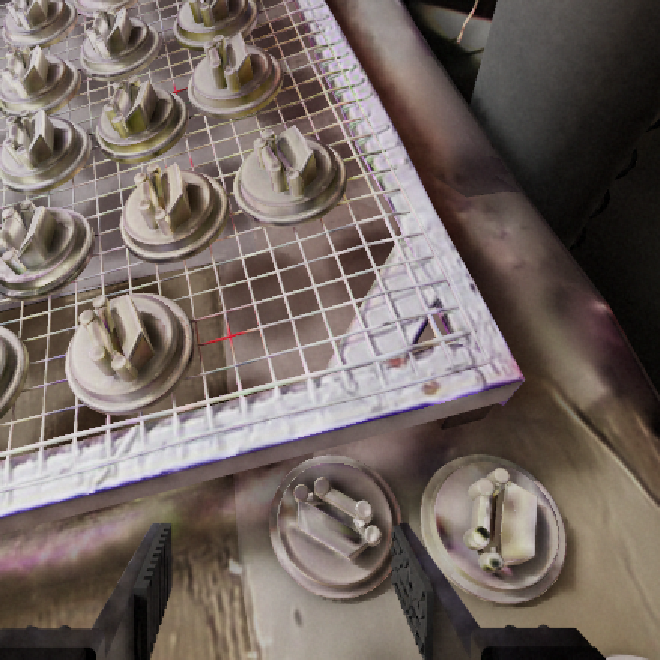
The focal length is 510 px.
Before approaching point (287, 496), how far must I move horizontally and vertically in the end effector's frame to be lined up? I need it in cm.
right 0.6 and down 1.2
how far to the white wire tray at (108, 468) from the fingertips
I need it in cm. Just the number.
9.0
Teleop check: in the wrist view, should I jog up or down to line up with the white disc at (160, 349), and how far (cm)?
up 6.5
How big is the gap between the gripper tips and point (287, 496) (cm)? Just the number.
7.6
